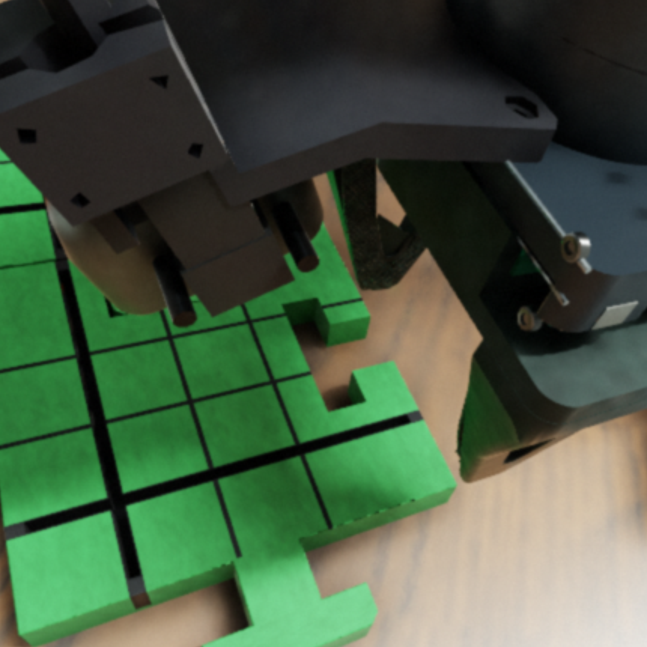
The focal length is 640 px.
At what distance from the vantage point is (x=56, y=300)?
0.791ft

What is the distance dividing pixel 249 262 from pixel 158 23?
0.040 meters

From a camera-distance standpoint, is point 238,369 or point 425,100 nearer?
point 425,100

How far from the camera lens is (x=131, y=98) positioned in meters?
0.070

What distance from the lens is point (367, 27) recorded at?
4.19 inches

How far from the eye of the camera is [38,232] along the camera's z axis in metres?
0.261

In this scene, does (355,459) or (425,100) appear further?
(355,459)

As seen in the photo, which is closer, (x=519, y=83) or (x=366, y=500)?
(x=519, y=83)

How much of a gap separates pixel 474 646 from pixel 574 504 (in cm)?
6.6

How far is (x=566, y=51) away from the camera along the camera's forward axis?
99 millimetres

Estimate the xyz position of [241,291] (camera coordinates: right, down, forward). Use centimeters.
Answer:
(-1.3, -0.5, 10.8)

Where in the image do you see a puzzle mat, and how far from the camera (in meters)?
(185, 441), 0.209 meters

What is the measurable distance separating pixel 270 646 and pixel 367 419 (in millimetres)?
80

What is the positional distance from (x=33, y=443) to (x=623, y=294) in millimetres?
177

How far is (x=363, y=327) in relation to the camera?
25.4cm

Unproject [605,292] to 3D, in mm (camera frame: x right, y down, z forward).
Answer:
(42, -4, 91)

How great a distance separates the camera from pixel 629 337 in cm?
11.0

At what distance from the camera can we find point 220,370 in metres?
0.227
